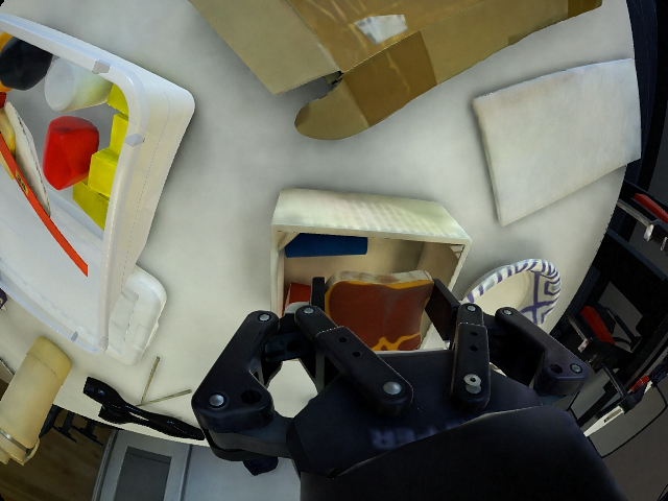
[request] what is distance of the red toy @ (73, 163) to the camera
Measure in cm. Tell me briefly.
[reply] The distance between the lens and the red toy @ (73, 163) is 13.3 centimetres.
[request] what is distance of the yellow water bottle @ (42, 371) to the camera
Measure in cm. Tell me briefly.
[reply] The distance between the lens and the yellow water bottle @ (42, 371) is 27.3 centimetres.
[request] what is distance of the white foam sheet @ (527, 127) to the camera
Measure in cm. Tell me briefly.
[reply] The distance between the lens and the white foam sheet @ (527, 127) is 18.2 centimetres.
